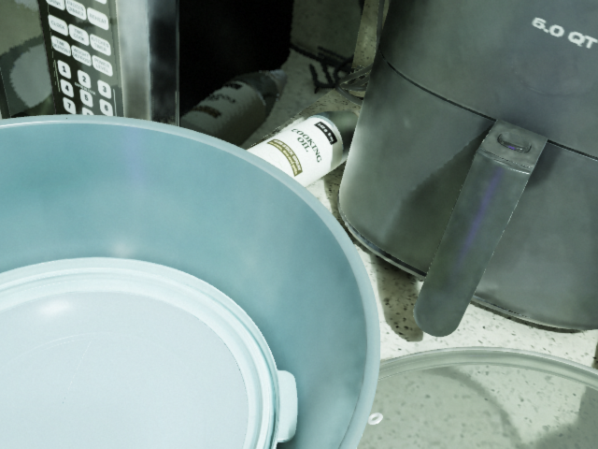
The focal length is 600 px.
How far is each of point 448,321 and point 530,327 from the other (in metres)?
0.111

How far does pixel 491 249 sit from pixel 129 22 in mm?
260

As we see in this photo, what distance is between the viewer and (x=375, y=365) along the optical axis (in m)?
0.265

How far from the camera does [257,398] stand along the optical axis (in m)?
0.341

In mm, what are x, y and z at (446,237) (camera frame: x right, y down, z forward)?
(92, 8, 371)

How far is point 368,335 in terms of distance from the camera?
10.95 inches

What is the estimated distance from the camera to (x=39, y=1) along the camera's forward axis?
0.402 metres

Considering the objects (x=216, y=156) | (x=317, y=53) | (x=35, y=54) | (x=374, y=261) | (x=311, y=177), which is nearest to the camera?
(x=216, y=156)

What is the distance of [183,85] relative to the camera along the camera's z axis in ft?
1.399

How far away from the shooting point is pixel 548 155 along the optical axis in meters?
0.372

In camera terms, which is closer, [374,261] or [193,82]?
[193,82]

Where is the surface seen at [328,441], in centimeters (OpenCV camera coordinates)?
(1.3, 9.7, 26.8)

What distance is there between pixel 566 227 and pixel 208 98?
0.898ft

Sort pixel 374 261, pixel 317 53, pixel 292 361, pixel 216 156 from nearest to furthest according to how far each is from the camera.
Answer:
pixel 292 361 < pixel 216 156 < pixel 374 261 < pixel 317 53

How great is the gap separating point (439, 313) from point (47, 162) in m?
0.269

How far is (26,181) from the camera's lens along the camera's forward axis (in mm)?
383

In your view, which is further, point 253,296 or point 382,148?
point 382,148

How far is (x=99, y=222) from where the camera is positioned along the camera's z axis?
40.5cm

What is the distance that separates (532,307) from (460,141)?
0.457 ft

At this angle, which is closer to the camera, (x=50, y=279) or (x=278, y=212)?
(x=278, y=212)

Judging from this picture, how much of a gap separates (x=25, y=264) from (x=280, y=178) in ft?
0.579

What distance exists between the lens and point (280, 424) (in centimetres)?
31.6

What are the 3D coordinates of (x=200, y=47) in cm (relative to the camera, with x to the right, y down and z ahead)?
(-6.9, -12.4, 42.3)
